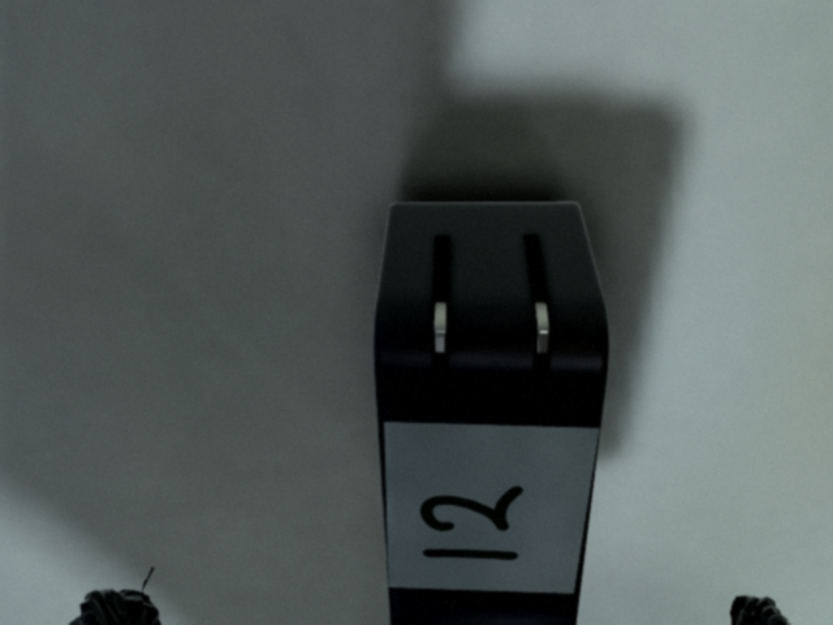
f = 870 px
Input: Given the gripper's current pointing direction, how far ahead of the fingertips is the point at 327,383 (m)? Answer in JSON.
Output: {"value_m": 0.07}
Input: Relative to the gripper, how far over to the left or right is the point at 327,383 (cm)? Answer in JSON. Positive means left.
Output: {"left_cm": 2}
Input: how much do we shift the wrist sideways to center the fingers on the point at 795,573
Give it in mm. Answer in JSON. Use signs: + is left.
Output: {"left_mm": -77}
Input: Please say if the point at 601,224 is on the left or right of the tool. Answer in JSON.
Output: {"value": "right"}
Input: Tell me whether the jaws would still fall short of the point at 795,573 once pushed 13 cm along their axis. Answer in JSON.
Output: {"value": false}
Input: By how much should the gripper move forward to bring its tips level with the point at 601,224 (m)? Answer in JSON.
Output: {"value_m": 0.06}
